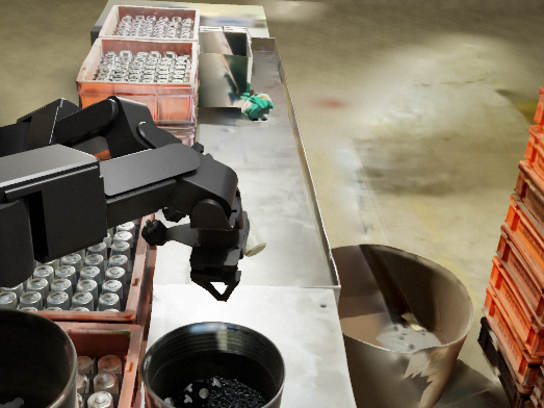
1. Tell me how far into the scene the spot at (181, 27) sits, measured from the camera. In cm, please.
It's about 250 cm away.
2. What's the range from the camera to the red crate near (176, 100) (cm)?
Around 190 cm.
3. Kindly provide the distance between the red crate near (176, 100) and the spot at (240, 208). In cm, please.
The distance is about 101 cm.
4. Tell which is farther away: the small cylindrical containers near (148, 24) or the bucket near (265, 368).
It would be the small cylindrical containers.
5. 87 cm — is the spot at (102, 98) closer than that to the camera?
no
